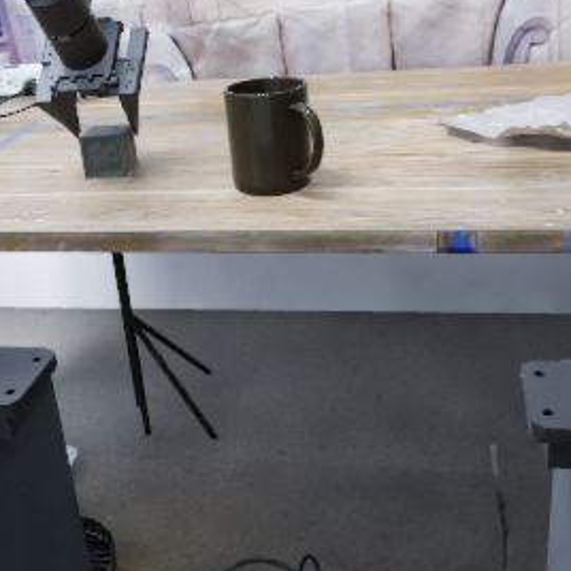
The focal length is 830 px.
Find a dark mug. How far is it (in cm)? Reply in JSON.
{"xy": [254, 120], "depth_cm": 84.3}
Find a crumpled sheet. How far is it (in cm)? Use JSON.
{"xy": [552, 116], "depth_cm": 101.0}
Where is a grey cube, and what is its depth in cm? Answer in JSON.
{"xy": [101, 145], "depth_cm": 98.0}
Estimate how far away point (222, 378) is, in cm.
216.1
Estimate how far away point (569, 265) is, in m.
2.249
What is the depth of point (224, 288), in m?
2.497
